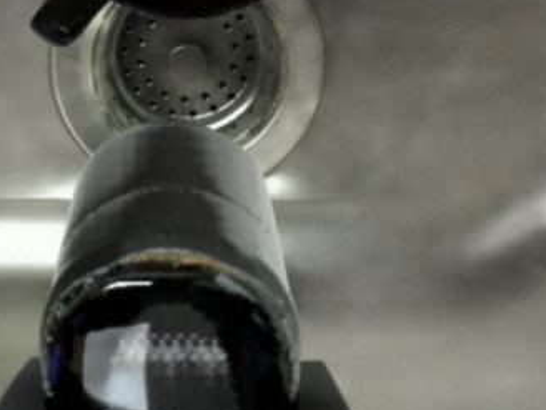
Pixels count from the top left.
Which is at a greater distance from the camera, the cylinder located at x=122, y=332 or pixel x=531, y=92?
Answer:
Pixel x=531, y=92.
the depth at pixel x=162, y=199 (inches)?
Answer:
3.0 inches.
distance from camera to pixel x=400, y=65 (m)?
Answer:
0.367 meters.
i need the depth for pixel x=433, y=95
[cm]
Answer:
37.4 centimeters.
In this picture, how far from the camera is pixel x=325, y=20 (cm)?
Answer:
35.6 centimeters.
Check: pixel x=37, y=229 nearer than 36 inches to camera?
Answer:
Yes.
